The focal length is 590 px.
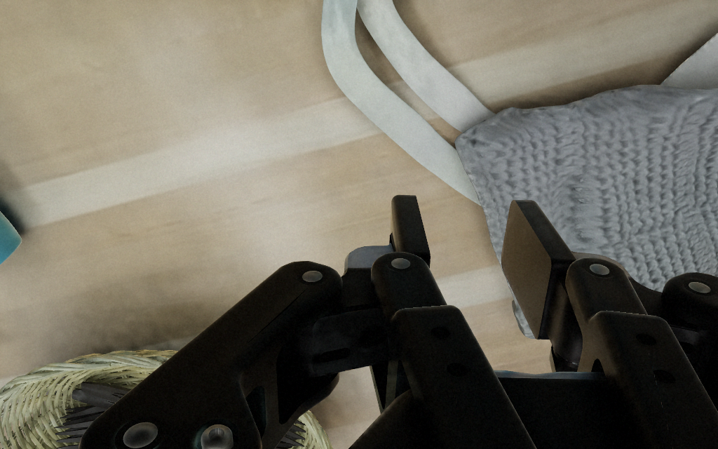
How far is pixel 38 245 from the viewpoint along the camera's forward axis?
0.389 meters

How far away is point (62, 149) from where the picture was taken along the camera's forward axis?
36.0 centimetres

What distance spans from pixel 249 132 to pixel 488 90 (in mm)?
141

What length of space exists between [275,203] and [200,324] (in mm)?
109

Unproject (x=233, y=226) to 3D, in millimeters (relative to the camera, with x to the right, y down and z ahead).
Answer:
(-80, 2, 377)

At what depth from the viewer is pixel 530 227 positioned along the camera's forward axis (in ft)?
0.484

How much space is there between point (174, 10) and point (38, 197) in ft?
0.499

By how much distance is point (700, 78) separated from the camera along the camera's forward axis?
1.030 ft

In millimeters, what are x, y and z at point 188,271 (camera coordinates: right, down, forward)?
(-113, 31, 392)

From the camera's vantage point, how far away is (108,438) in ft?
0.256

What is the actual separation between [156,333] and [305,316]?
1.110 ft

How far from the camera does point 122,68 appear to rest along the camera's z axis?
0.338 metres

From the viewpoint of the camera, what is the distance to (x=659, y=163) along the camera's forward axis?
32.0cm

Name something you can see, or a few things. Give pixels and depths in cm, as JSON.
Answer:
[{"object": "dark fork", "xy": [109, 390], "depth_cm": 41.6}]

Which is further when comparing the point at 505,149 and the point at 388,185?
the point at 388,185

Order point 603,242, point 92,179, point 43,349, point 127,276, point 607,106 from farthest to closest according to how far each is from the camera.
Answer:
1. point 43,349
2. point 127,276
3. point 92,179
4. point 603,242
5. point 607,106

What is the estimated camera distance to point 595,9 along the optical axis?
315 millimetres

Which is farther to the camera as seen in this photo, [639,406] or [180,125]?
[180,125]
